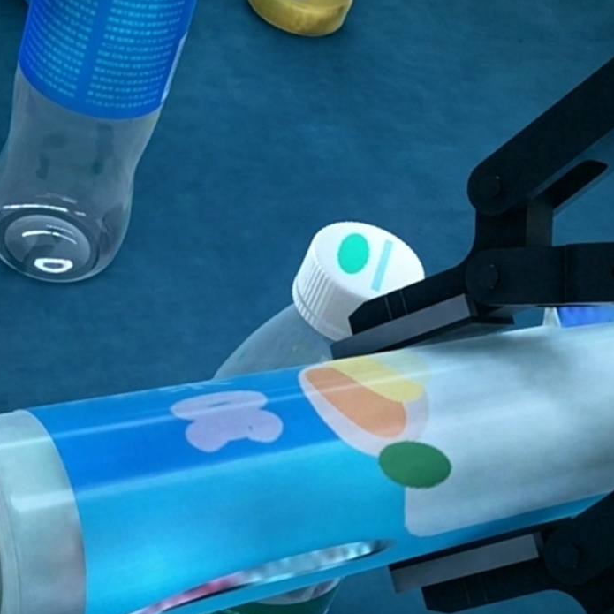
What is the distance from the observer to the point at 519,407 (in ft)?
1.09

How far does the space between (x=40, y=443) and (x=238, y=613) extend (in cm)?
19.0

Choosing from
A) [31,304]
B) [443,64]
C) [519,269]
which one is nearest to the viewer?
[519,269]

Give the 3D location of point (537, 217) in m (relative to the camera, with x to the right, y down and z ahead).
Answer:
(0.050, -0.019, 0.339)

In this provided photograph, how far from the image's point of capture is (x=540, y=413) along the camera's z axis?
0.34m

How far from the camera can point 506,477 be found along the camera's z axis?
1.085 ft

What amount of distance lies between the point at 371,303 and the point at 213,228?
1.392ft

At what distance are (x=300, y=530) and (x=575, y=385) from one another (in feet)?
0.24

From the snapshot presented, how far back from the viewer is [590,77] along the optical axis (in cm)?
32.2

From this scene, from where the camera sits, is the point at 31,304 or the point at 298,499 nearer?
the point at 298,499

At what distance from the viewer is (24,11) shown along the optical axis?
856 millimetres

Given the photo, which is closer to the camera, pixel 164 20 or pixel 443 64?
pixel 164 20

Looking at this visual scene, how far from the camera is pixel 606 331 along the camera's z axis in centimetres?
35.9

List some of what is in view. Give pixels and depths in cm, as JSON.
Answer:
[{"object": "clear bottle", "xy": [94, 45], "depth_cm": 61.7}]

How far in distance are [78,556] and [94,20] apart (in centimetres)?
36.6

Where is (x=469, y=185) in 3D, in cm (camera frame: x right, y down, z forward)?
(3.5, -2.6, 33.6)

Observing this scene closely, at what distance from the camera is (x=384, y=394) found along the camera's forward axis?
0.32 m

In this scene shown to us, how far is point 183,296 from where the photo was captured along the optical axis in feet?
2.39
